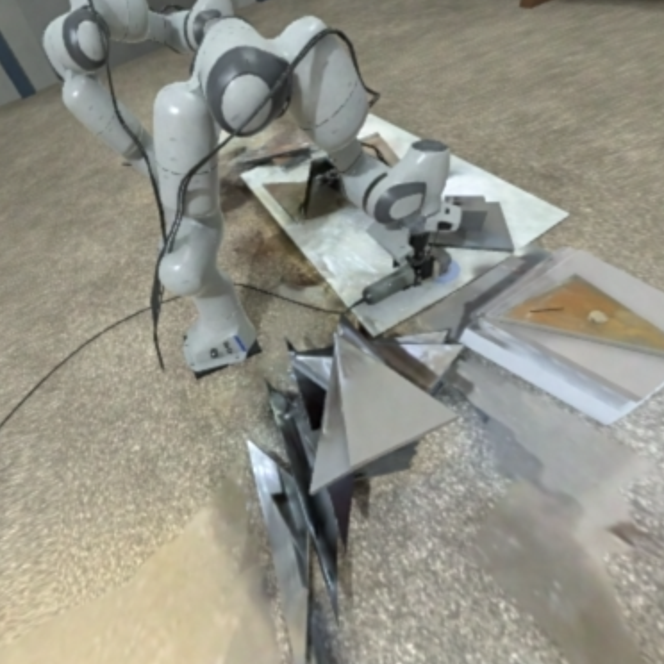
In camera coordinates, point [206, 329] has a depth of 869mm.
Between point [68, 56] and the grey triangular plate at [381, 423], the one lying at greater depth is point [68, 56].
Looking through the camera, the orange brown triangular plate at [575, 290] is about 863mm away.
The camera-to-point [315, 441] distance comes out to 626mm.
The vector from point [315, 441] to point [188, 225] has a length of 504mm.
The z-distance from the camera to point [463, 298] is 1018mm.
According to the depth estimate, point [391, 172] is 764mm from the camera.
